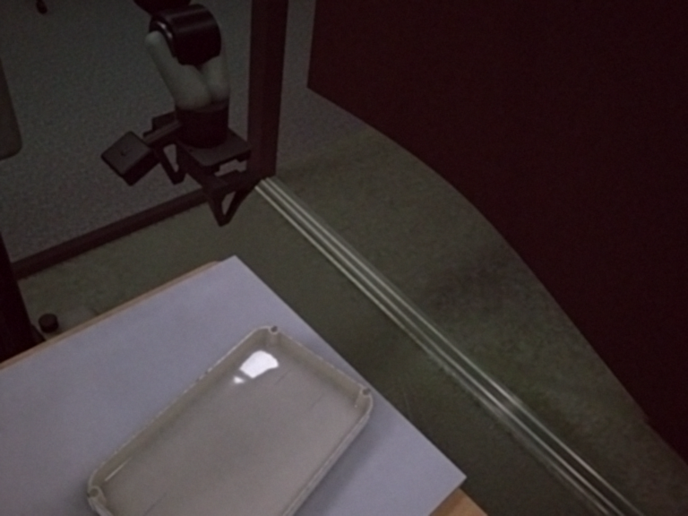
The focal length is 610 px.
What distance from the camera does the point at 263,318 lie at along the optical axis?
923 millimetres

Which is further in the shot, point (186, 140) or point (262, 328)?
point (262, 328)

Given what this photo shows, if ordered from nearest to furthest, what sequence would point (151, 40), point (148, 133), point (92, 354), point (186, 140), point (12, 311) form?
point (151, 40), point (186, 140), point (148, 133), point (92, 354), point (12, 311)

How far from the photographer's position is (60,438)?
74.4 centimetres

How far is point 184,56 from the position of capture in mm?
589

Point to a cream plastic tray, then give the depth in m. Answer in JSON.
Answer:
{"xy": [194, 472], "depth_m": 0.727}

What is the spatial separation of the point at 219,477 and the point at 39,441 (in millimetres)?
223

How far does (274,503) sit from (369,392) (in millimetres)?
185

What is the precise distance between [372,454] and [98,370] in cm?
38.3

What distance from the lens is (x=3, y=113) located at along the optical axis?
0.77 metres

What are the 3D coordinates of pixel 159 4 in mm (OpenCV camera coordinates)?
(-178, -244, 586)

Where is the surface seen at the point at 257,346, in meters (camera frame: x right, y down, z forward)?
(-0.125, 0.127, 0.875)

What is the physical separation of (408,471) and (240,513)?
0.22 metres

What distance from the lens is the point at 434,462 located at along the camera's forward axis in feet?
2.59

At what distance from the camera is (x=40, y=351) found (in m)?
0.83

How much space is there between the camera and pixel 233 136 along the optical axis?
0.67m

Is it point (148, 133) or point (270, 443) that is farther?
point (270, 443)

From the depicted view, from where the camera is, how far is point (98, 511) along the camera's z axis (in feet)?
2.22
